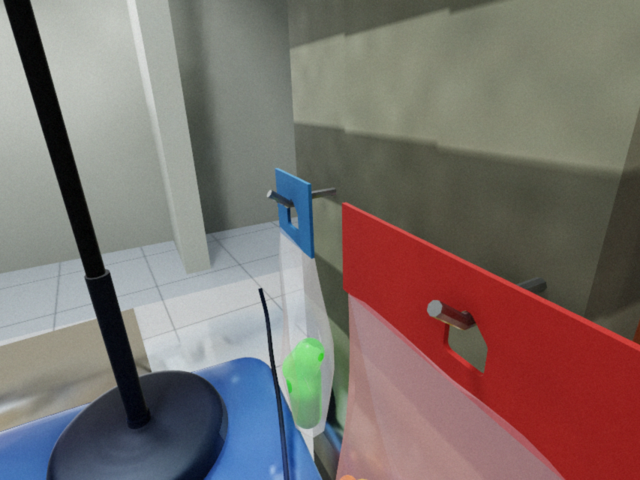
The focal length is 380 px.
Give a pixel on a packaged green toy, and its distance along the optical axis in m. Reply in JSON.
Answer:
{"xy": [316, 364], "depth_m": 0.240}

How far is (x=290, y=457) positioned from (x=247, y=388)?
0.229ft

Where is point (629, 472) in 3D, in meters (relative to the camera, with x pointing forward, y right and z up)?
(0.077, 0.062, -0.047)

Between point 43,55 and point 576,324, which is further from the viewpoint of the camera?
point 43,55

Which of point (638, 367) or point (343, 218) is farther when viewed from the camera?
point (343, 218)

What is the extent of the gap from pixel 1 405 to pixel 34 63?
134.1 cm

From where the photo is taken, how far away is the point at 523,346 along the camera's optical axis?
0.094 metres

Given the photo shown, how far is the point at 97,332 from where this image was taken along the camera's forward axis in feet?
4.653

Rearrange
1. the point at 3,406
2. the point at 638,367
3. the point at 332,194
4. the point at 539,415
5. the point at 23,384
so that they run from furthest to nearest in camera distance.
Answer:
the point at 23,384 → the point at 3,406 → the point at 332,194 → the point at 539,415 → the point at 638,367

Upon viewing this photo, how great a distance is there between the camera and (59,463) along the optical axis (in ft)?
0.774

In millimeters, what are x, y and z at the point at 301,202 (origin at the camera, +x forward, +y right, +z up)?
(208, -10, 21)

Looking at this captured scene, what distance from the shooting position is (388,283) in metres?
0.143

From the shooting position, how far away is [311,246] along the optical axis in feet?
0.684

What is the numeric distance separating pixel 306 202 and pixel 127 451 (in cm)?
19.5

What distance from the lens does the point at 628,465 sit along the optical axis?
3.02 inches

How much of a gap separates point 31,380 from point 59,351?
140 millimetres

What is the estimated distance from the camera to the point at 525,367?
95 millimetres

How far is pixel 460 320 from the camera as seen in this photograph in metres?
0.104
